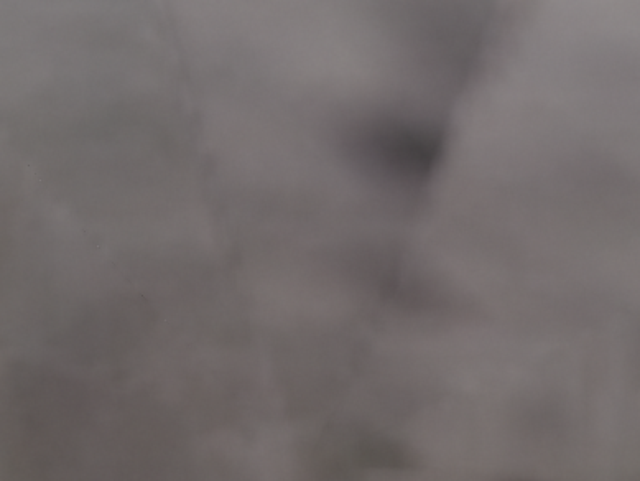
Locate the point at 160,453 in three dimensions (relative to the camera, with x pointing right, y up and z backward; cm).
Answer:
(-1.1, -1.5, -6.8)

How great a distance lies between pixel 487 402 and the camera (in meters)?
0.061

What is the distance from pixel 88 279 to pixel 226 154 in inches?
0.48

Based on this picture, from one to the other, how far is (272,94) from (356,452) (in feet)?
0.085

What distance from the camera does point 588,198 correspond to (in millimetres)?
54

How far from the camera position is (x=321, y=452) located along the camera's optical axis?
0.067 metres

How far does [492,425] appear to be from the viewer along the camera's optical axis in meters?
0.062

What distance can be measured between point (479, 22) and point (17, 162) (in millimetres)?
28

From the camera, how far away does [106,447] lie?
6.7 cm

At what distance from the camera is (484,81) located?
0.053 metres

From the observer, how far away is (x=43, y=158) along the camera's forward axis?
0.058 metres

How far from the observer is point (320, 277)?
6.1 cm

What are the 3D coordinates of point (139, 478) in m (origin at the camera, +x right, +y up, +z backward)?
(-0.013, -0.017, -0.068)

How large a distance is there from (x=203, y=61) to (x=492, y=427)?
0.097ft

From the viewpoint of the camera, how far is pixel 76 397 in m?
0.065

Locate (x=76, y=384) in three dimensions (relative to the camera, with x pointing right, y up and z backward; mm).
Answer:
(-16, -10, -64)
